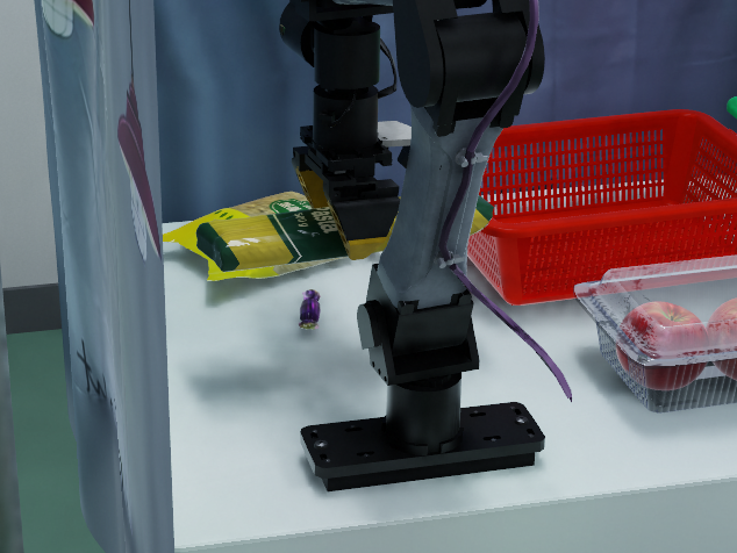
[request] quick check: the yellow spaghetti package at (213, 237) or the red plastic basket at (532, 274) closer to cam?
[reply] the yellow spaghetti package
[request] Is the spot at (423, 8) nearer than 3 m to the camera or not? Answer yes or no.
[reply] yes
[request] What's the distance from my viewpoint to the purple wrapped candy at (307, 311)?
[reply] around 1.72 m
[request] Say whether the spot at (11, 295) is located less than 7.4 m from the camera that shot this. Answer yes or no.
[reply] yes
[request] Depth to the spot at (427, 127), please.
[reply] around 1.31 m
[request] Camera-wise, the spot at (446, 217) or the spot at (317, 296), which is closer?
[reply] the spot at (446, 217)
